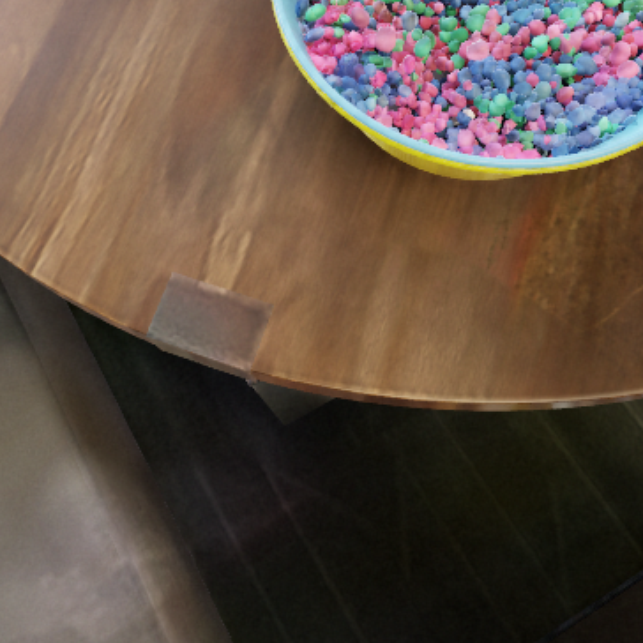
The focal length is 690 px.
[request] Assess if the surface at (605,363) is at a larger distance from the camera than the surface at (267,532). Write 1 for yes and 0 for no.
[reply] 0
[request] How far back from the lens is the surface at (202,60)? (Unit: centimeters)
[reply] The surface at (202,60) appears at a camera distance of 32.2 cm.
[request] What depth would a depth sensor at the camera report for the surface at (37,59)? (Unit: centimeters)
[reply] The estimated depth of the surface at (37,59) from the camera is 32.4 cm.
[request] The surface at (437,249) — depth? (Unit: centimeters)
[reply] The depth of the surface at (437,249) is 29.7 cm.
[request] Does the gap between the lens and the surface at (149,530) exceed 43 cm? Write 1 for yes and 0 for no.
[reply] 1
